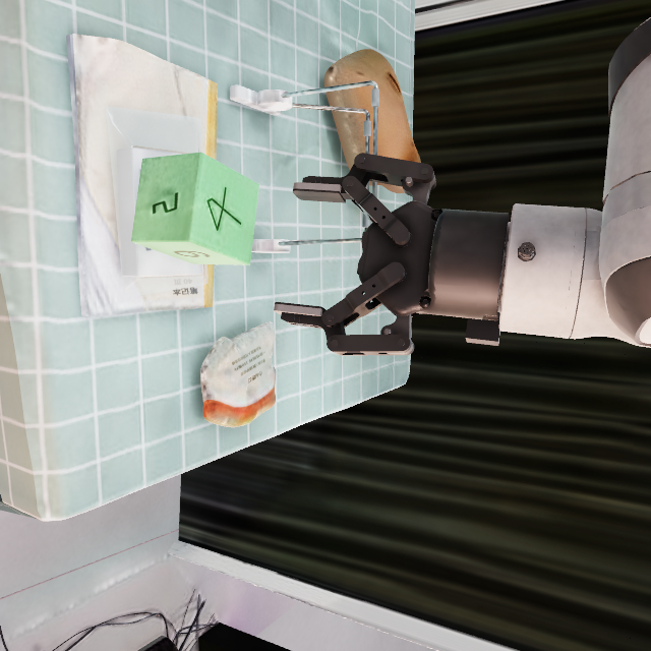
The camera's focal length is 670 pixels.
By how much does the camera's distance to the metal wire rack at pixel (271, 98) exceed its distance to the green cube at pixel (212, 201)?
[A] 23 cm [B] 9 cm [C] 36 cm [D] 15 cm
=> D
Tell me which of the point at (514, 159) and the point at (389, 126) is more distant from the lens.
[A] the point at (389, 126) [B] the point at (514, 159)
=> B
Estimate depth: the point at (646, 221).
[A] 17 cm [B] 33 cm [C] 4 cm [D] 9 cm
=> B
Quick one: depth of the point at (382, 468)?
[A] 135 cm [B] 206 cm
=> A
